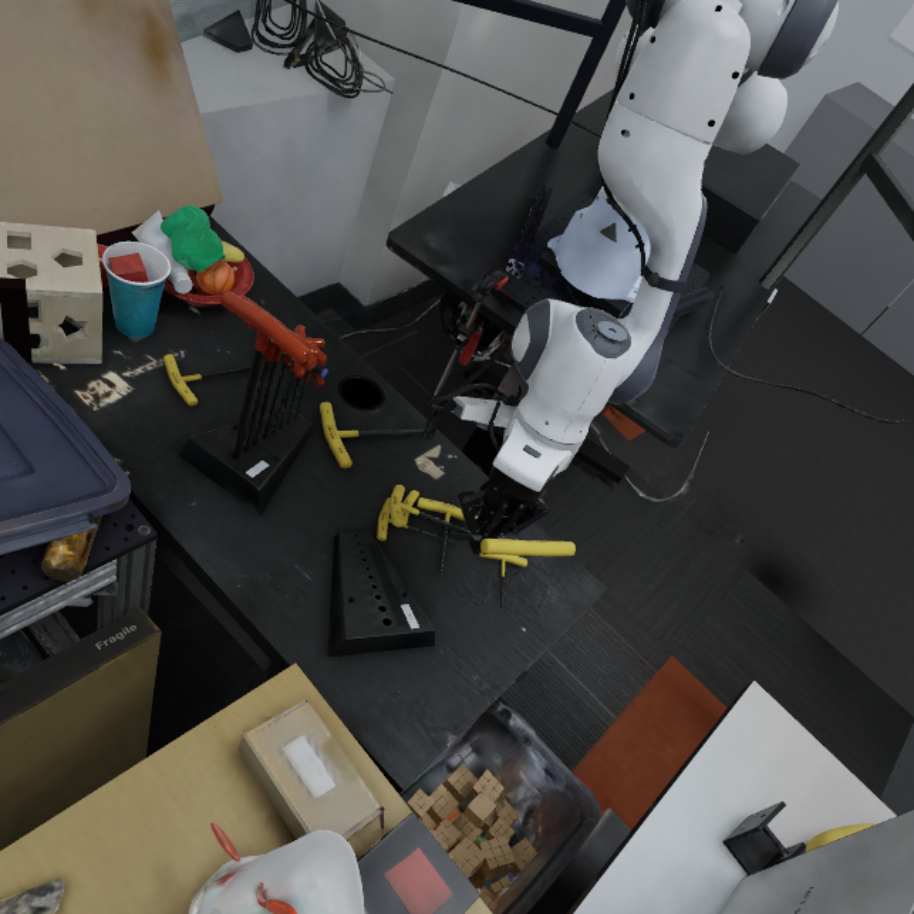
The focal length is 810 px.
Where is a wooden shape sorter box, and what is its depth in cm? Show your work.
Position in the image: (51, 283)
Edges: (44, 226), (44, 362)
Apparent span = 362 − 226 = 136 px
True span ≈ 19.4 cm
Depth = focal length × true span / apparent span = 810 × 19.4 / 136 = 115.5 cm
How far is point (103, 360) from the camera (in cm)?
124.5
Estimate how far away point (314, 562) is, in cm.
115.5
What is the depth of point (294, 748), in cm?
91.7
